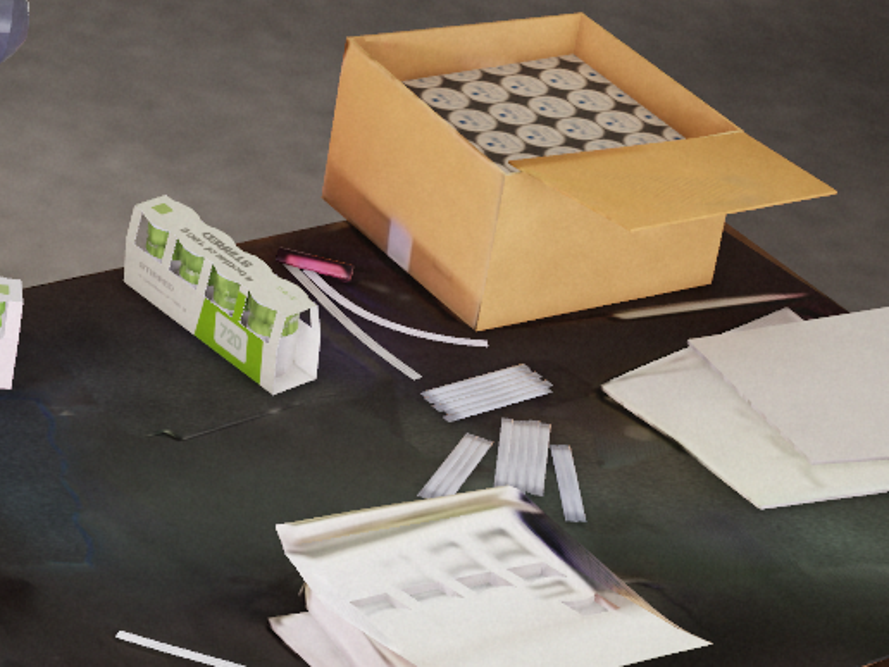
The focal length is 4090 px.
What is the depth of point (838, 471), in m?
4.428
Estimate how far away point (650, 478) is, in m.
4.368
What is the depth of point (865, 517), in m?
4.360
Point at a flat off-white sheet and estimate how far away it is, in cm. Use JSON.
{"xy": [836, 419], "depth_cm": 451.6}
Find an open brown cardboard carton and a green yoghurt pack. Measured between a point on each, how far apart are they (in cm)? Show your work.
Open brown cardboard carton: pixel (557, 249), depth ≈ 460.0 cm
Green yoghurt pack: pixel (169, 276), depth ≈ 449.6 cm
Difference in the image plane ≈ 43.3 cm
Depth difference = 460.0 - 449.6 = 10.4 cm
Straight-line distance = sqrt(difference in the image plane^2 + depth difference^2) = sqrt(43.3^2 + 10.4^2) = 44.5 cm
